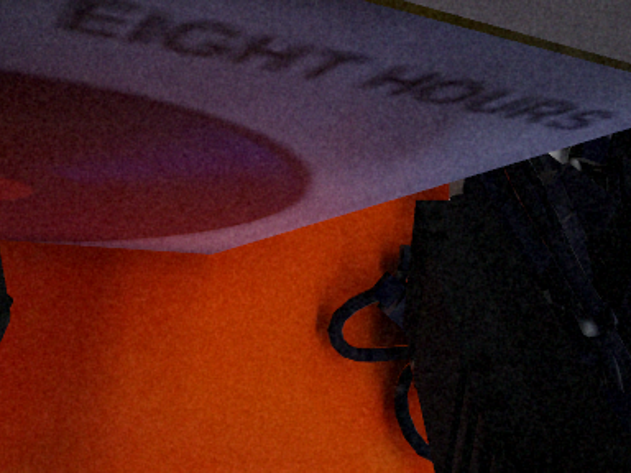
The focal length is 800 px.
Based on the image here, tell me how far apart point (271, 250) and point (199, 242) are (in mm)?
30

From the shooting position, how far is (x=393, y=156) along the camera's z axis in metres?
0.101

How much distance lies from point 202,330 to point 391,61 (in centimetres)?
11.9

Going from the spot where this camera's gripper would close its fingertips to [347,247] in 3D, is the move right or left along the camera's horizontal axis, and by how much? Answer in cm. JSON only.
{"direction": "right", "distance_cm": 1.9}

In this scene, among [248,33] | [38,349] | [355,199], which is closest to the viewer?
[248,33]

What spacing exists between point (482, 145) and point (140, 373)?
0.100m

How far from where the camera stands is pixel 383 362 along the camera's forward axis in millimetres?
204

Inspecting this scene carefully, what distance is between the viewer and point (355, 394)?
0.197 metres

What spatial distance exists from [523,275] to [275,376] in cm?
12.2

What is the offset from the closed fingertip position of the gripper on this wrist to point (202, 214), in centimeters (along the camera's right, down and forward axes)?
(-0.8, -0.7, 5.0)

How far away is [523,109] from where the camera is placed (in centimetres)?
8.4

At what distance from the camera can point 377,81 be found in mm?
74

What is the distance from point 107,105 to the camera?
7.9cm

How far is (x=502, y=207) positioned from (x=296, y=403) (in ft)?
0.217

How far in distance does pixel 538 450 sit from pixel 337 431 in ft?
0.474

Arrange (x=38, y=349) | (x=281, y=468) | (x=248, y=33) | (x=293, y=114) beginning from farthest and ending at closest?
(x=281, y=468) > (x=38, y=349) > (x=293, y=114) > (x=248, y=33)

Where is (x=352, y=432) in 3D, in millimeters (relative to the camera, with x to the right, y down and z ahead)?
(9, 48, 195)

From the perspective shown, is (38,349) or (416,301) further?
(38,349)

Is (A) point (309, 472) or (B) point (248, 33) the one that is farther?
(A) point (309, 472)

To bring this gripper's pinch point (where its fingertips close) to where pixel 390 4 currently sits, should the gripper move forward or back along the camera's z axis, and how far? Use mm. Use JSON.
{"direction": "back", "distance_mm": 26}

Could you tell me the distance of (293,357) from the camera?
0.621 feet

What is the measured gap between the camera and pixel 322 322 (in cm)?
19.5

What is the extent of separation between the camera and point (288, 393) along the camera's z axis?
18.7cm

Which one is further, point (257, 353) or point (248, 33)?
point (257, 353)

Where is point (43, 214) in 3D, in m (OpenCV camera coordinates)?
(-0.046, -0.004, 0.132)

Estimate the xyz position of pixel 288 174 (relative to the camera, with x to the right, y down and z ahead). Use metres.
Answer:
(-0.004, -0.008, 0.109)

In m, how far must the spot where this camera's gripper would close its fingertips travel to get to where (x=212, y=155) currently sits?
0.018
